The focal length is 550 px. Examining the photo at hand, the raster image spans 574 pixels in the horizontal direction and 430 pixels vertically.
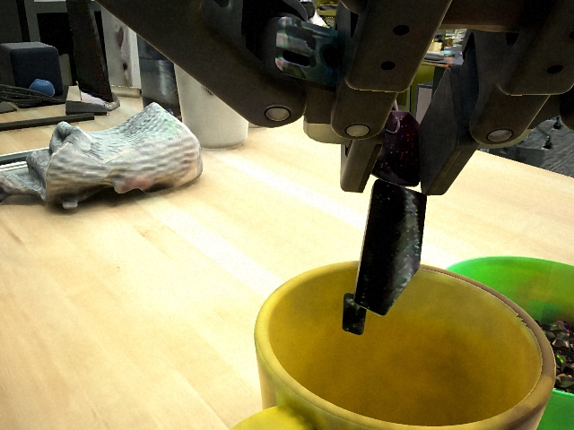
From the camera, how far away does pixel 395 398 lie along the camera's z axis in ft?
0.75

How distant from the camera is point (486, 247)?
1.454ft

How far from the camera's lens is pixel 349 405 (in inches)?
9.15

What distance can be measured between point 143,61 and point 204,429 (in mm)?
613

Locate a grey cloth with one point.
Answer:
(170, 163)

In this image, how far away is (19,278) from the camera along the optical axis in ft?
1.28

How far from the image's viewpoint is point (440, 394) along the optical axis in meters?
0.22

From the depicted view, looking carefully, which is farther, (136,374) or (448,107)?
(136,374)

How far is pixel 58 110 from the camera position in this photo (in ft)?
2.83

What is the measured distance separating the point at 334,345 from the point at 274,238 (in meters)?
0.24

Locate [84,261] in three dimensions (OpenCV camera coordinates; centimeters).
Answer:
(-15.2, 3.5, 41.3)

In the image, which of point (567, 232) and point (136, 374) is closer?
point (136, 374)

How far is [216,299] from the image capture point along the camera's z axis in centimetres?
36.7

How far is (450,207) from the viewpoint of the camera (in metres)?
0.52

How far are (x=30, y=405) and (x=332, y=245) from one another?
0.24 m

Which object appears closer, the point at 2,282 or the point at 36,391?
the point at 36,391

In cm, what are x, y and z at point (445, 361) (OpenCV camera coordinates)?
(6.1, 5.6, 21.2)

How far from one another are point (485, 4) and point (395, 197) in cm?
7.9

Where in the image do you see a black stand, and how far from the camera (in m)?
[98,94], 0.869 m
